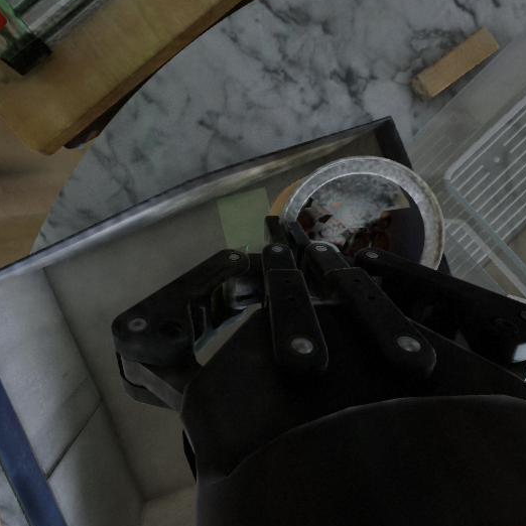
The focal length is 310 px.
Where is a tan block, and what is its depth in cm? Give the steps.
Position in the image: (455, 68)
Edges: (446, 53), (462, 75)
Size in the image = sqrt((462 - 446)**2 + (75 - 53)**2) = 27 px
Actual size ~ 2.5 cm
Depth = focal length * actual size / size in the image = 310 * 2.5 / 27 = 28.7 cm
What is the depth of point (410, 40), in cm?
29.9
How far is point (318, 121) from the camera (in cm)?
30.2
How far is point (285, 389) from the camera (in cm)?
7.0
